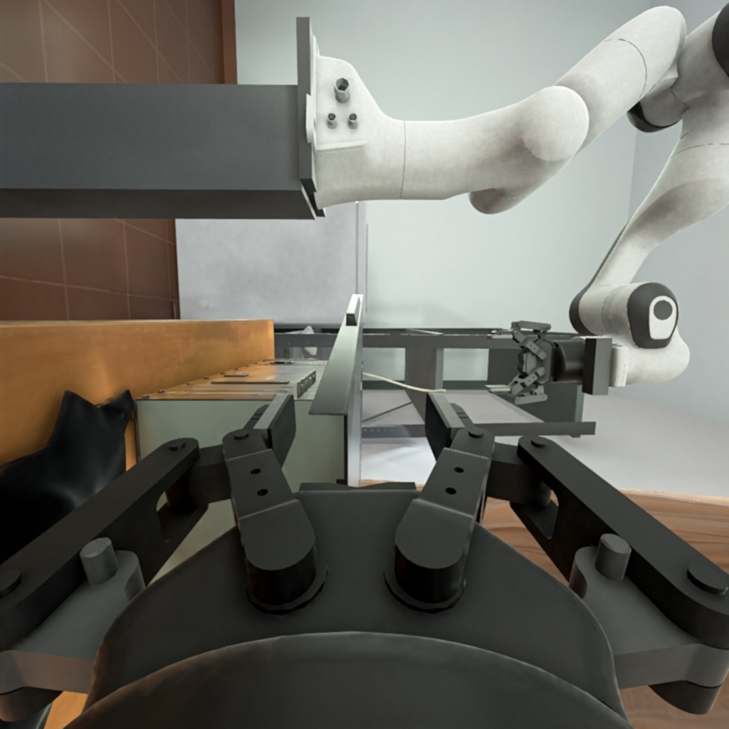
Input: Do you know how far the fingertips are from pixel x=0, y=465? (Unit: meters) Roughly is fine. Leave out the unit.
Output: 0.19
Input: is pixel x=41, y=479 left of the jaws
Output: Yes
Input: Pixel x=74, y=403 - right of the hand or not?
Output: No
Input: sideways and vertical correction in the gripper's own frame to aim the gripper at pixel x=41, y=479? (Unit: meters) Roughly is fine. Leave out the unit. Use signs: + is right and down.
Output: [-0.17, 0.04]
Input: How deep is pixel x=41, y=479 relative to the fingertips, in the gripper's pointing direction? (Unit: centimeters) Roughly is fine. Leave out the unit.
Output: 1
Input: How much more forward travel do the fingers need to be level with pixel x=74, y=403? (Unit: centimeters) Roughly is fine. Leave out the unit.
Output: 5
